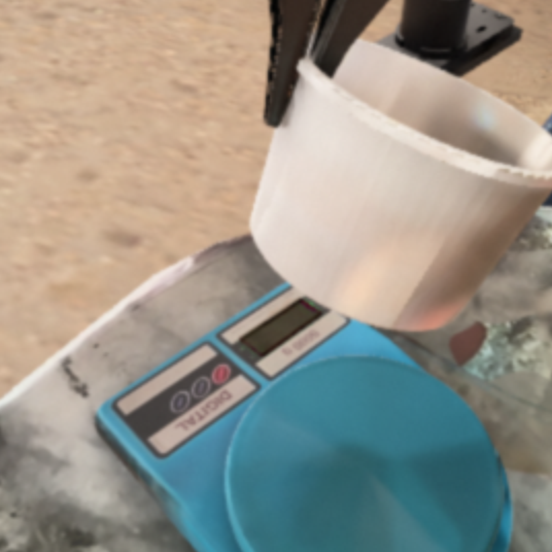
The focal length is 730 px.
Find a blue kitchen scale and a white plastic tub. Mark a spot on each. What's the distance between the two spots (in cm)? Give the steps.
Blue kitchen scale: at (318, 505), depth: about 33.0 cm
White plastic tub: at (412, 200), depth: about 22.2 cm
Difference across the image: about 14.0 cm
Depth difference = 33.0 - 22.2 = 10.8 cm
Distance = sqrt(difference across the image^2 + depth difference^2) = sqrt(14.0^2 + 10.8^2) = 17.7 cm
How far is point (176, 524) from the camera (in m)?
0.352
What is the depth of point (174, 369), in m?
0.411
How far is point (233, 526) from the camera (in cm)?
32.3
